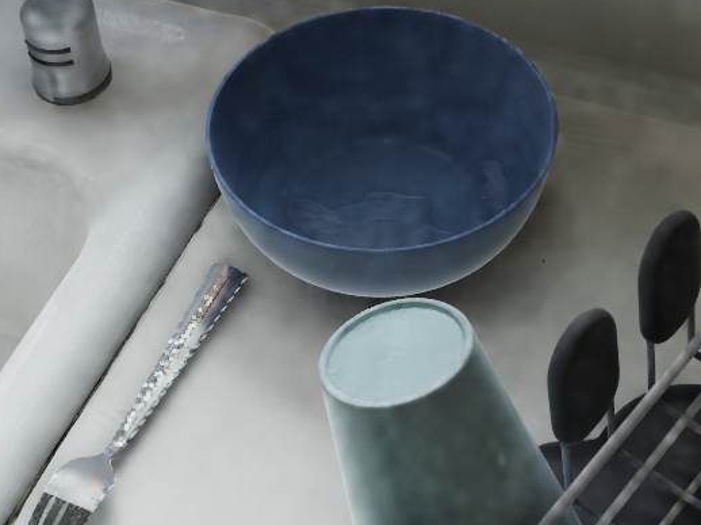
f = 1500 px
**What's the camera's distance to the silver fork @ (85, 493) (inches)? Format: JSON**
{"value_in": 25.8}

**Can I get the width of the blue bowl @ (344, 203) (inches)? Format: JSON**
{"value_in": 6.6}

**Camera distance of the blue bowl @ (344, 203) (inches)? Format: JSON**
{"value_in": 30.4}

